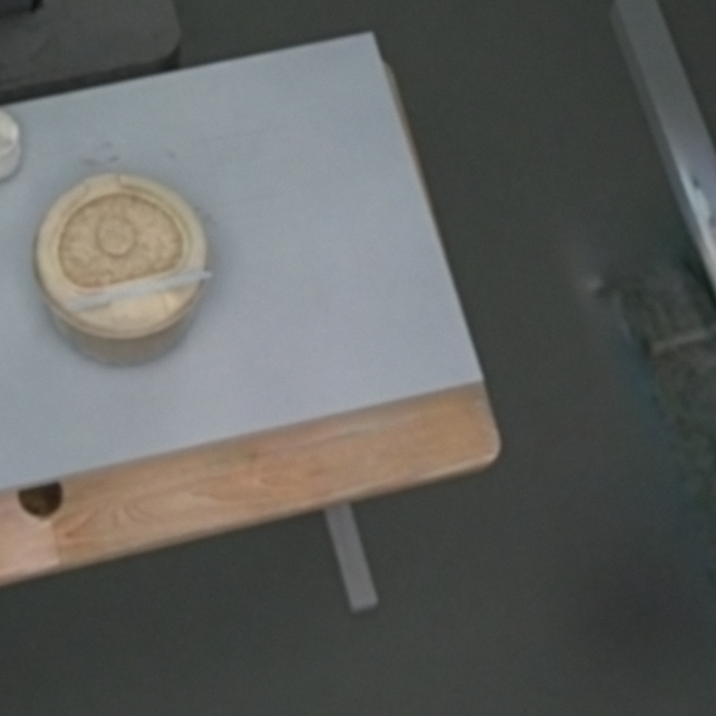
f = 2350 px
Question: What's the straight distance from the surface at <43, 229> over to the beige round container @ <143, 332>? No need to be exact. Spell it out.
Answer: Seventeen centimetres

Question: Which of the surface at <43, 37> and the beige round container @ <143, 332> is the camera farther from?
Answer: The surface at <43, 37>

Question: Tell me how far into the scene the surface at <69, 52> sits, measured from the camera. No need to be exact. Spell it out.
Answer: Three hundred forty-eight centimetres

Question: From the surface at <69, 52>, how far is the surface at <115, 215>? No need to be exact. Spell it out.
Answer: Seventy-nine centimetres

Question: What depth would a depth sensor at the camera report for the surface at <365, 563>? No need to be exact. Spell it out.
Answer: Three hundred forty-four centimetres

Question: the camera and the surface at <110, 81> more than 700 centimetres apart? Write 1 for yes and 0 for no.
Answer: 0

